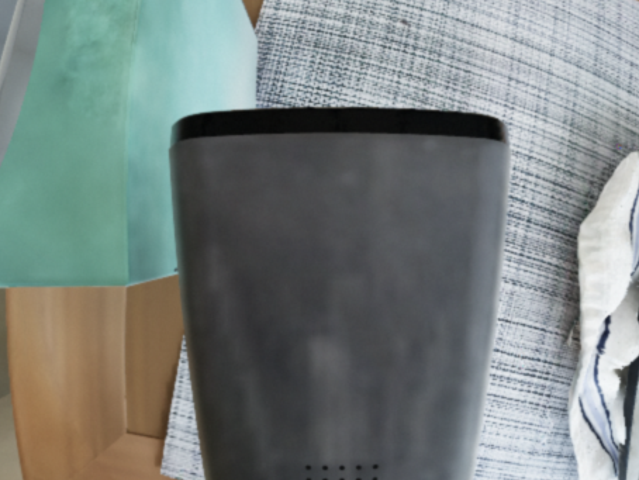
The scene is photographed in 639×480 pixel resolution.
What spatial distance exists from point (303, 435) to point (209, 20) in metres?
0.116

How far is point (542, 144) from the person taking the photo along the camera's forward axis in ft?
0.668

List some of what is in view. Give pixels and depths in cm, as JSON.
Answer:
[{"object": "dark gray remote control", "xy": [294, 237], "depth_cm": 5.9}]

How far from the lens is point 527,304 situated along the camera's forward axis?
205mm

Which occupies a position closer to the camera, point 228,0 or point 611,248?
point 228,0

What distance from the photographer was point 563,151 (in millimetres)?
203

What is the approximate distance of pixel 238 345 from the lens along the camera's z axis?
61mm

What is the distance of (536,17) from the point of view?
7.93 inches

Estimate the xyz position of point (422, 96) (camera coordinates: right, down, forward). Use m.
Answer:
(0.049, -0.069, 0.205)

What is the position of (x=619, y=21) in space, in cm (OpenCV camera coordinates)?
(17.2, -13.0, 19.9)

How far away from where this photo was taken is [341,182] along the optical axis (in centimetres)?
5.8

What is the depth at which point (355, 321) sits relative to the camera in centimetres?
5.9

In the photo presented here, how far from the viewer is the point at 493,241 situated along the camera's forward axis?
60 millimetres

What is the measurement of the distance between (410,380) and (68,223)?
6.7cm

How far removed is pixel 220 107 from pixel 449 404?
115mm

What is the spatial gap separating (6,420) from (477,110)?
0.622 metres

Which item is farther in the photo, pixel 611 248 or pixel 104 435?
pixel 104 435

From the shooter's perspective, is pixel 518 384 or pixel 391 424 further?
pixel 518 384
